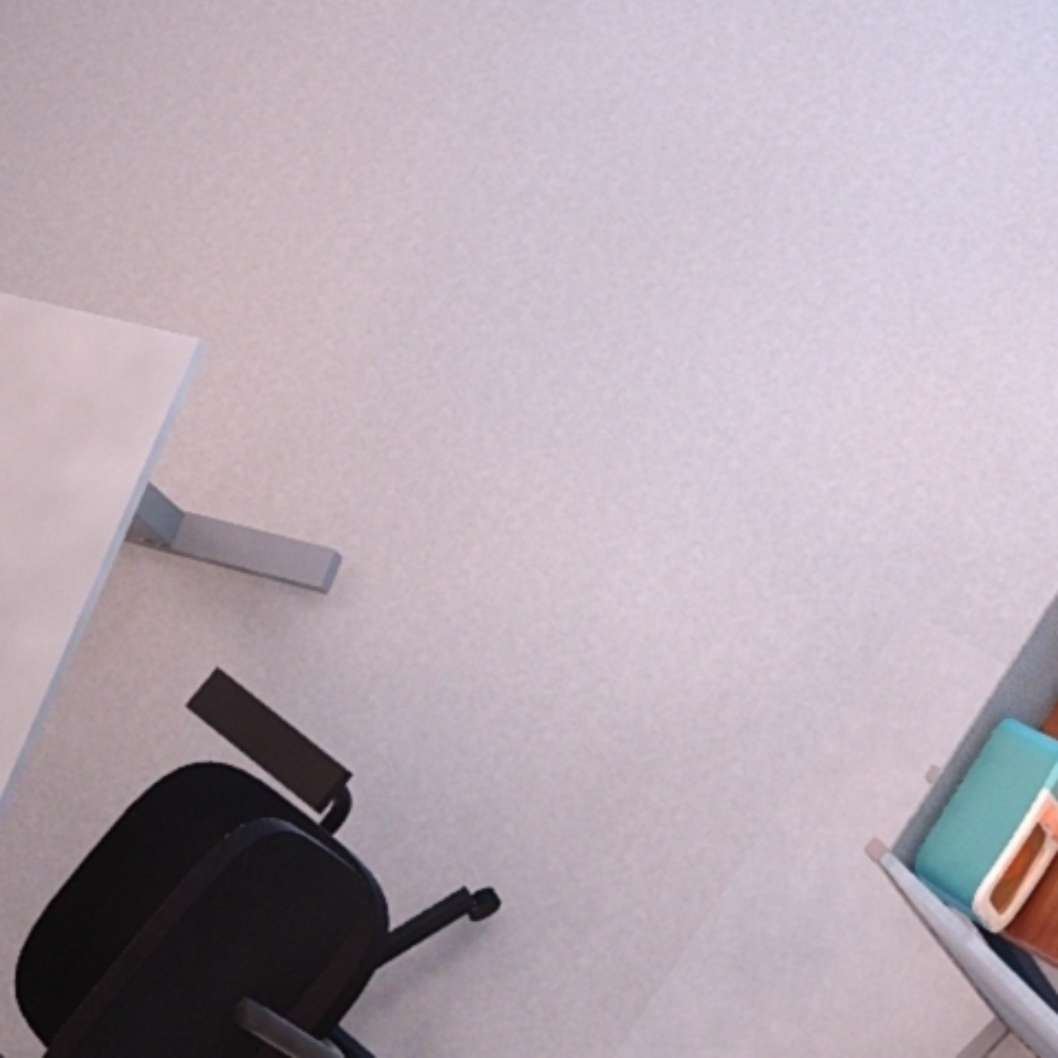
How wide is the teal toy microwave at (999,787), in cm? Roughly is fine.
24 centimeters
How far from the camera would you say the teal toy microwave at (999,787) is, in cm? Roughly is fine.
358 centimeters
